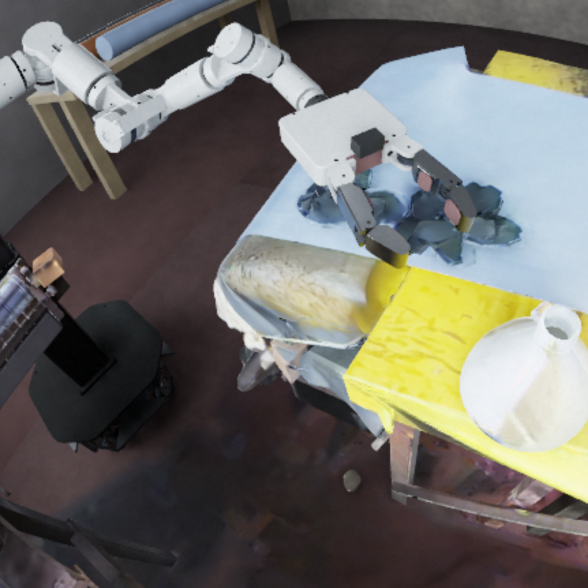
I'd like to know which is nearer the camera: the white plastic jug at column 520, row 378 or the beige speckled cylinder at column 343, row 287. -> the white plastic jug
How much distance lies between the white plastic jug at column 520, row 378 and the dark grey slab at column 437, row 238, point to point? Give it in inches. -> 8.4 in
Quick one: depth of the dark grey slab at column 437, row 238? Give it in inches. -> 20.3 in
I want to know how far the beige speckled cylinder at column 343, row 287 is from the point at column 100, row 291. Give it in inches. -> 68.0 in
